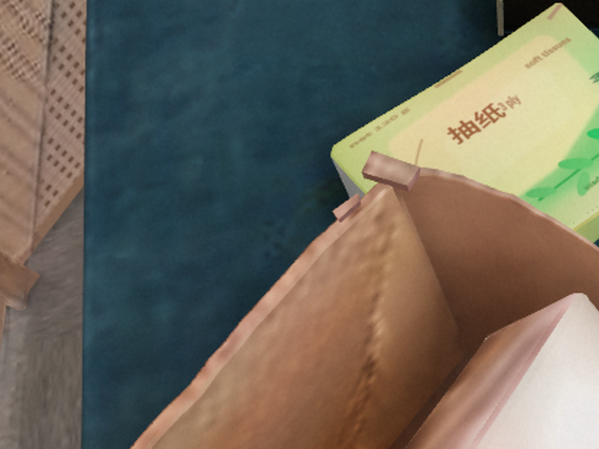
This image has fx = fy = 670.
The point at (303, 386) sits 194 millimeters from the camera.
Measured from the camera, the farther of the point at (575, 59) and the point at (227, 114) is the point at (227, 114).
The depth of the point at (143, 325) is 347 millimeters.
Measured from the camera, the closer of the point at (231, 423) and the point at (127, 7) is the point at (231, 423).
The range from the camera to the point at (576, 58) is 279 millimeters.
